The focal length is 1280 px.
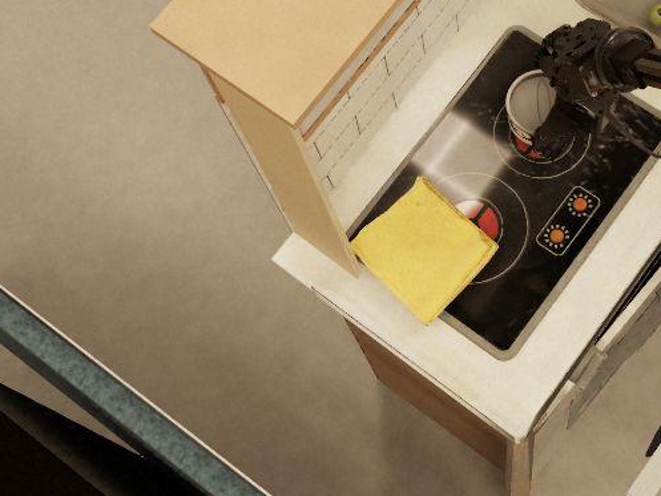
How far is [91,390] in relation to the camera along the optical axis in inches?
41.38

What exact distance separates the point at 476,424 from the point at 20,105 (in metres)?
0.947

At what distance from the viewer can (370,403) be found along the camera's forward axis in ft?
5.993

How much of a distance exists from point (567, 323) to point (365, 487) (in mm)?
732

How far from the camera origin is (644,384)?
5.821 feet

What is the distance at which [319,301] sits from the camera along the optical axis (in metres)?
1.884

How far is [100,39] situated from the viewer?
81.57 inches

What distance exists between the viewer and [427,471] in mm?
1785

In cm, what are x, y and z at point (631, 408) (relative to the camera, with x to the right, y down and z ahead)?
(41.9, 22.6, 176.7)

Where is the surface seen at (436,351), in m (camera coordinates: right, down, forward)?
(0.095, 0.092, 1.139)

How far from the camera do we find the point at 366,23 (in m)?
0.765

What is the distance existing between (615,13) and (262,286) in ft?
2.752

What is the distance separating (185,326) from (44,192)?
31.5 centimetres

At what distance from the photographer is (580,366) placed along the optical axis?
3.799ft
